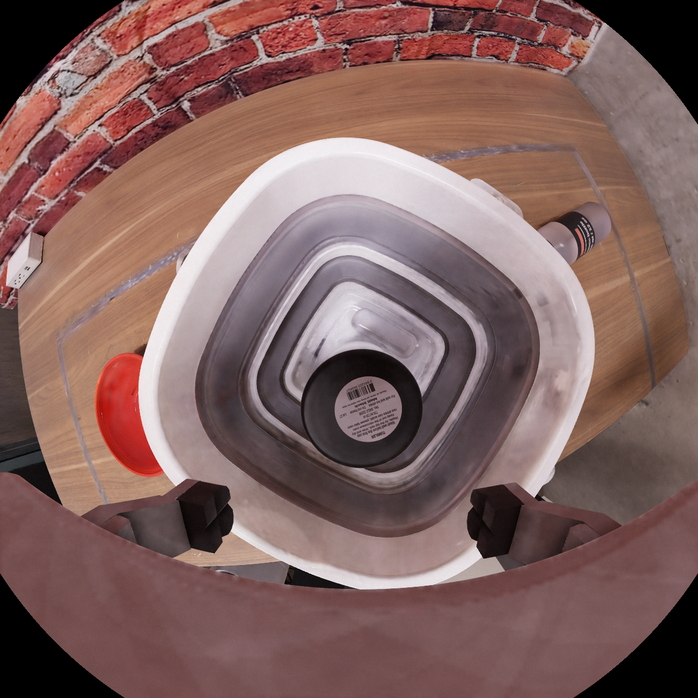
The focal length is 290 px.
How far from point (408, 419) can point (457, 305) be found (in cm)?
12.0

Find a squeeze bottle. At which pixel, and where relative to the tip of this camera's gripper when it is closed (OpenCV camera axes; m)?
(578, 239), offset (0.292, -0.191, 0.183)

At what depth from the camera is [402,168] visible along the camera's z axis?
0.431ft

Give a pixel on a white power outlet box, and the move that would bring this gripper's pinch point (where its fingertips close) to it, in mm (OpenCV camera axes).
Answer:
(37, 262), offset (-676, -240, 252)

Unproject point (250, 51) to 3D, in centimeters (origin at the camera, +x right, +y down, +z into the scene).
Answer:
(-15.3, -46.2, 25.0)

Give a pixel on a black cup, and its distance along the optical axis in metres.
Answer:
(343, 414), 0.157 metres

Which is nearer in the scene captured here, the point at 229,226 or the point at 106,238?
the point at 229,226

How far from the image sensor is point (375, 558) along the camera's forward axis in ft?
0.473

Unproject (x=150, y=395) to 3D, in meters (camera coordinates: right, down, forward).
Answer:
(-0.109, 0.025, 0.130)

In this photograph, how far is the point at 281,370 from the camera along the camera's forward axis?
0.973ft

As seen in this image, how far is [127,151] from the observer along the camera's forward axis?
323 millimetres

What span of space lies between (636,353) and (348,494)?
53.1 cm

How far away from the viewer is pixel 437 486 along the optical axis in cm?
19.4

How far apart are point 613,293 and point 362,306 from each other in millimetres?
425

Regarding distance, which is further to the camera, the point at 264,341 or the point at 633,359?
the point at 633,359

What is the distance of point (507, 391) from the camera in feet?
0.601

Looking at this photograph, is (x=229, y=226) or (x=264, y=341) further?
(x=264, y=341)

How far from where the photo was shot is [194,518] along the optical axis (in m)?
0.063

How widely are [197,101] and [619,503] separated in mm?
1616

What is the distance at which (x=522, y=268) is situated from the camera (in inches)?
5.79
